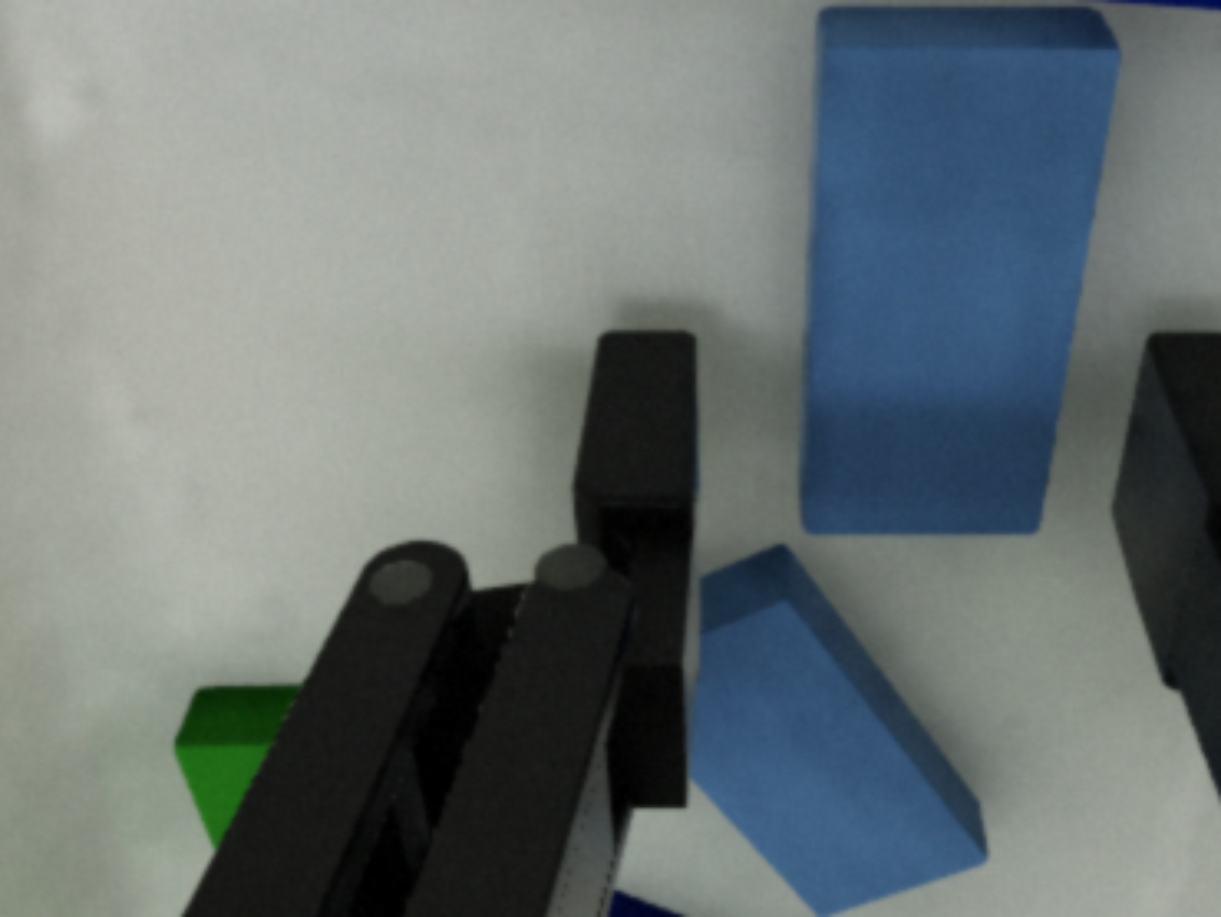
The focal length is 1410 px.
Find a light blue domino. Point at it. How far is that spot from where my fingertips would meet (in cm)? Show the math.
Where the fingertips would meet: at (912, 436), depth ≈ 11.0 cm
Light blue domino: at (988, 173), depth ≈ 9.6 cm
Ahead = object depth - fingertip depth = 9.6 - 11.0 = -1.4 cm
Right of the fingertips ≈ 0.3 cm
Down from the fingertips ≈ -1.9 cm
Distance = √(ahead² + right² + down²) = √((-1.4)² + 0.3² + (-1.9)²) = 2.4 cm
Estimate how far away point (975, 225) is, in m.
0.10
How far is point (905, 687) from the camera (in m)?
0.14
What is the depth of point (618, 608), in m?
0.08
